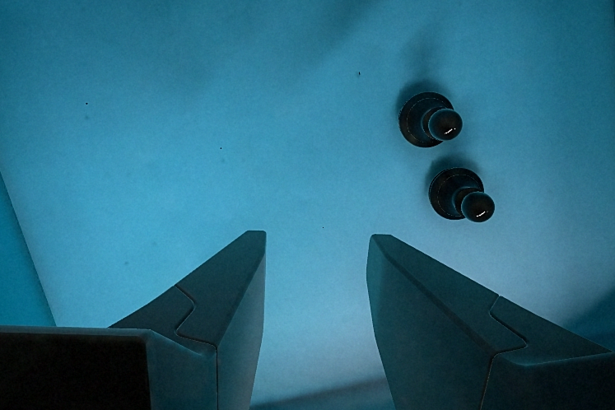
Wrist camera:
To be in line with the black chess pawn near <424, 131>, the fingertips should slide 0.03 meters to the right.
To point right at the point at <58, 79>, I need to shift 0.07 meters to the left and 0.03 meters up.
The gripper's remaining advance to be level with the black chess pawn near <424, 131> is 0.04 meters.
The distance between the lens and the point at <58, 79> is 0.15 meters.
